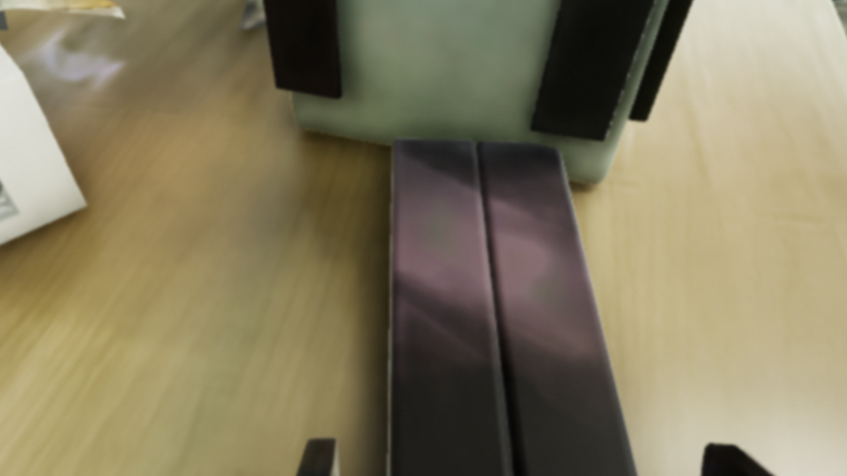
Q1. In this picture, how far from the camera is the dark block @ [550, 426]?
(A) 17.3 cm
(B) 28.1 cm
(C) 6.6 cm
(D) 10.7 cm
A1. A

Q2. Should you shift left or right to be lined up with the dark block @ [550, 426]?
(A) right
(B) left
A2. A

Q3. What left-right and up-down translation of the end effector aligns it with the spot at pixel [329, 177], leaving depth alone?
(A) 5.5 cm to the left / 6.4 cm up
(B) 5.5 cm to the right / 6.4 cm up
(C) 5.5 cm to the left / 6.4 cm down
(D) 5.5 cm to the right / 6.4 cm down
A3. A

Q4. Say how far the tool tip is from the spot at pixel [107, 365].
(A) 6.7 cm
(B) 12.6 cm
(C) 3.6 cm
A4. B

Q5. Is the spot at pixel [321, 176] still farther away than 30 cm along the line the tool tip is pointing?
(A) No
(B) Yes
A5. A

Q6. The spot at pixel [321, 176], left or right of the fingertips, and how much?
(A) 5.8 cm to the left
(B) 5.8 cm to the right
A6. A

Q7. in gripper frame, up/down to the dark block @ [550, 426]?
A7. 0.3 cm up

